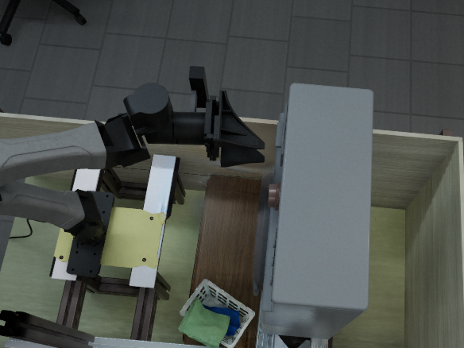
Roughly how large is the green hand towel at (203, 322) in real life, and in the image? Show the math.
Physical size ≈ 9.9 cm
Opposite edges: (186, 313), (224, 334)
Size in pixels = √((224 − 186)² + (334 − 313)²) = 43 px
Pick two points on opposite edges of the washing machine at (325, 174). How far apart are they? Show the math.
Physical size ≈ 48.7 cm
Opposite edges: (312, 337), (333, 86)
Size in pixels = √((333 − 312)² + (337 − 86)²) = 252 px
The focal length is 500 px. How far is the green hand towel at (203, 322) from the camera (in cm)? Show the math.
Distance from the camera = focal length × physical size ÷ size in pixels = 500 × 9.9 ÷ 43 = 115.1 cm
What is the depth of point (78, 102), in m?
2.359
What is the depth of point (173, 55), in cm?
245.7
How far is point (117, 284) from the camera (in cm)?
131.8
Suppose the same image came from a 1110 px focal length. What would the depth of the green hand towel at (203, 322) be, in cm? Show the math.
Distance from the camera = focal length × physical size ÷ size in pixels = 1110 × 9.9 ÷ 43 = 255.6 cm
